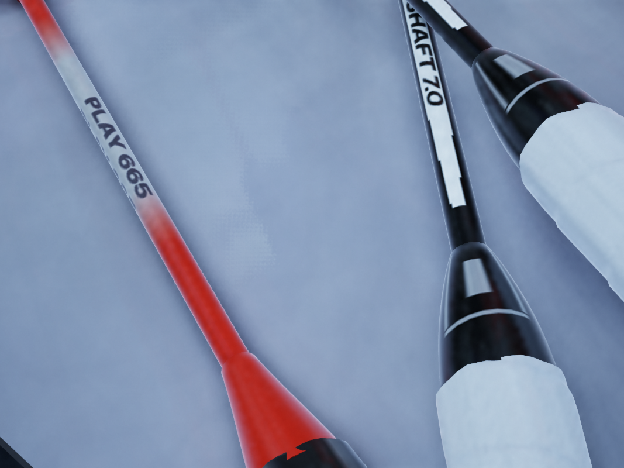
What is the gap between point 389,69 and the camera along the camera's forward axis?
0.35 m

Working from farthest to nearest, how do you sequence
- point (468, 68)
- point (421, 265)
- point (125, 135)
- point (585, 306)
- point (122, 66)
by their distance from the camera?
point (122, 66) → point (125, 135) → point (468, 68) → point (421, 265) → point (585, 306)

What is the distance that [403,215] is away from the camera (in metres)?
0.31

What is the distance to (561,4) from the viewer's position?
346mm

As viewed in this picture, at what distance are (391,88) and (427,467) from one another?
0.12 metres

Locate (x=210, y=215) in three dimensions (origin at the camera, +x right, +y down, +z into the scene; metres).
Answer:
(-0.027, -0.005, 0.327)

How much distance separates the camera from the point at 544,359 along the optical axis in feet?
0.73

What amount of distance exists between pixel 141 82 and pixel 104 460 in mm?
136

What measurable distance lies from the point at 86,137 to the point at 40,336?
0.244ft

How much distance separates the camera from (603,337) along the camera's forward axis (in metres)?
0.27

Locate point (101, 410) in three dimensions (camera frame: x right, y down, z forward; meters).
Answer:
(-0.050, 0.042, 0.292)

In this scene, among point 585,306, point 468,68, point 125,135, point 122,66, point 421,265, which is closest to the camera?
point 585,306

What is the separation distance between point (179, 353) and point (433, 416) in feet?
0.22

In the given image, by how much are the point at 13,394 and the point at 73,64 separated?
4.39 inches

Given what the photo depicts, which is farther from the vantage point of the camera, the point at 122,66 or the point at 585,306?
the point at 122,66

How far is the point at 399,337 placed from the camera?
28.2cm

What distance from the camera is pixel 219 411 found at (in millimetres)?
282

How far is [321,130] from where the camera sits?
338 millimetres

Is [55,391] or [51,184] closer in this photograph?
[55,391]

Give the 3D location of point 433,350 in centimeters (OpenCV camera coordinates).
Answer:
(2.7, 2.6, 27.7)

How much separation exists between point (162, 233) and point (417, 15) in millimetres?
85

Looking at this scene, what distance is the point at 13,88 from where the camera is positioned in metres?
0.39
